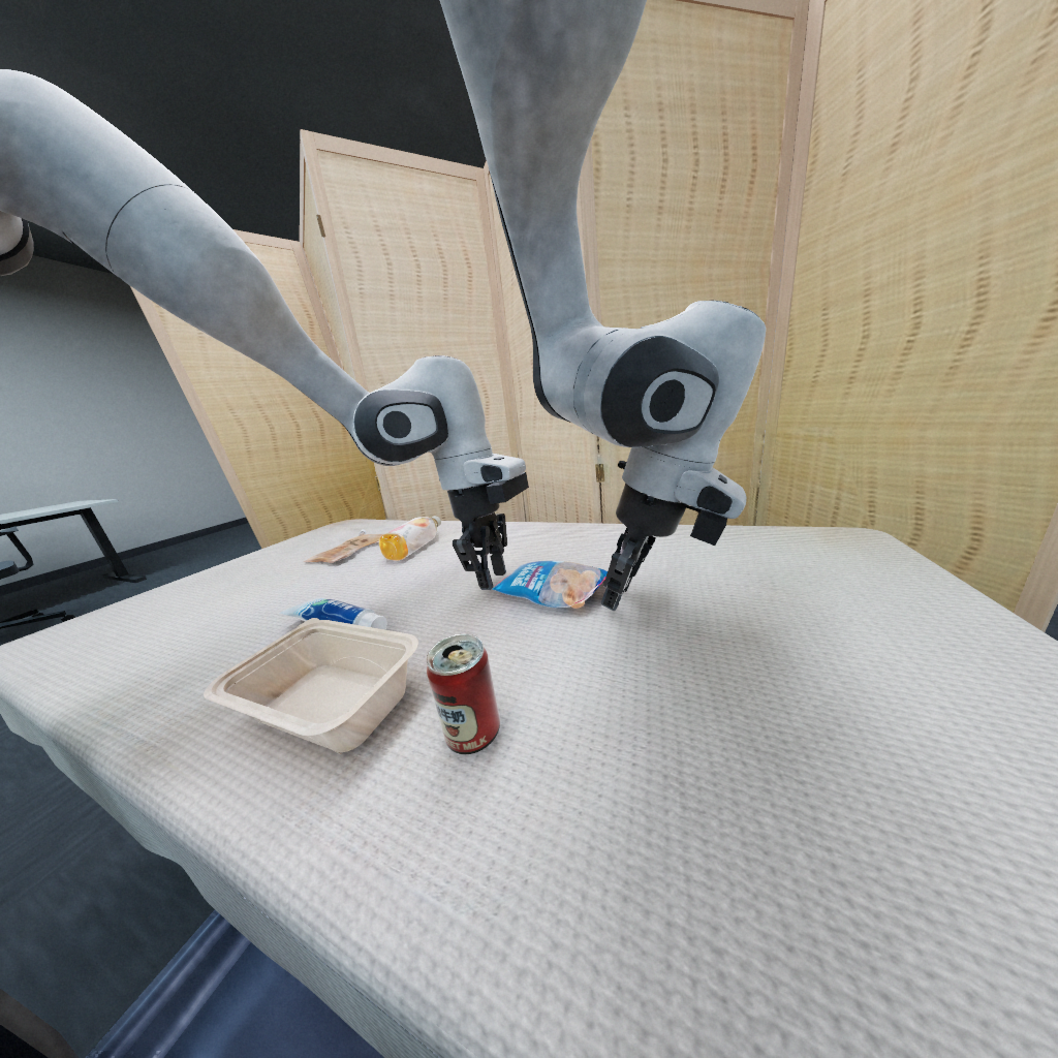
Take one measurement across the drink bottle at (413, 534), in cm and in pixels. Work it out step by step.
Actual size: about 15.9 cm
Opposite edges: (381, 553), (436, 522)
Apparent size = sqrt((436 - 381)^2 + (553 - 522)^2) = 63 px
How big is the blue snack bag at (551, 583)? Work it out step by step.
Actual size: about 15.6 cm
Opposite edges: (499, 581), (599, 585)
Apparent size = sqrt((599 - 499)^2 + (585 - 581)^2) = 100 px
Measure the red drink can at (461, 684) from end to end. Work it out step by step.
Actual size: about 9.9 cm
Opposite edges: (450, 636), (478, 750)
Apparent size = sqrt((478 - 450)^2 + (750 - 636)^2) = 117 px
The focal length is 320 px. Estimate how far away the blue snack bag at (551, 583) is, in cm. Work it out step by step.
Distance from the camera = focal length * actual size / apparent size = 320 * 15.6 / 100 = 49.9 cm
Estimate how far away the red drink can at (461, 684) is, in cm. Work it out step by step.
Distance from the camera = focal length * actual size / apparent size = 320 * 9.9 / 117 = 27.1 cm
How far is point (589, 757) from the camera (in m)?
0.266
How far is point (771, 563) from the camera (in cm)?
52.7
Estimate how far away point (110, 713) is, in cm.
37.9
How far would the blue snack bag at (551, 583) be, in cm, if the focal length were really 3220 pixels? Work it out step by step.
Distance from the camera = focal length * actual size / apparent size = 3220 * 15.6 / 100 = 502.3 cm
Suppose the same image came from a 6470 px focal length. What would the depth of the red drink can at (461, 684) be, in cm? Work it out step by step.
Distance from the camera = focal length * actual size / apparent size = 6470 * 9.9 / 117 = 547.5 cm
